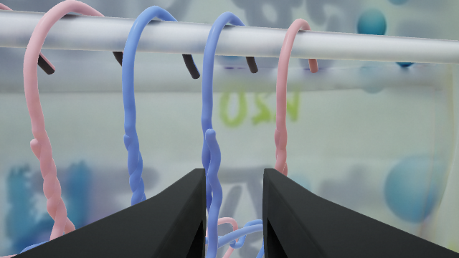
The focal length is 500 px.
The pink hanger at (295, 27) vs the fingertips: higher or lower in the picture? The pink hanger at (295, 27) is higher in the picture.
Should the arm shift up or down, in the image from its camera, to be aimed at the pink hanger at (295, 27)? Up, as the camera sees it.
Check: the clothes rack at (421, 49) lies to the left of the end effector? No.
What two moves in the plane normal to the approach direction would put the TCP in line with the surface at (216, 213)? 0.01 meters to the left and 0.05 meters down, then it's aligned.
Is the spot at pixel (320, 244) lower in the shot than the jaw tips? Yes.
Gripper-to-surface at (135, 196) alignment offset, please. 0.04 meters to the left and 0.04 meters down should do it.
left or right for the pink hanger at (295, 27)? I'd say right.
